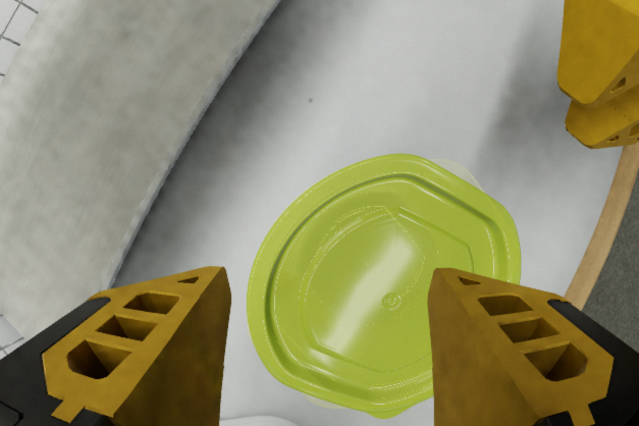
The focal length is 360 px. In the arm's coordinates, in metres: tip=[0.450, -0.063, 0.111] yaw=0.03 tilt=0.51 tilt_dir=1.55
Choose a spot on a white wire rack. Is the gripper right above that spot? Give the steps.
White wire rack: pixel (51, 210)
Going straight down, the gripper lands at: (328, 259)
Gap right in the image ≈ -0.164 m
Gap up in the image ≈ 0.006 m
Image right, in the arm's axes = (cos(yaw), sin(yaw)) = (cos(0.03), sin(0.03)) = (1.000, 0.030)
Image up, in the arm's axes = (-sin(yaw), cos(yaw)) = (-0.030, 1.000)
Move = gap right × image right + gap up × image up = -0.164 × (1.000, 0.030) + 0.006 × (-0.030, 1.000) = (-0.164, 0.001) m
Goal = tip + move = (0.450, -0.063) + (-0.164, 0.001) = (0.286, -0.062) m
Distance to move = √((-0.164)² + 0.001²) = 0.164 m
Lined up (within 0.02 m)? 0.164 ≥ 0.02, so no
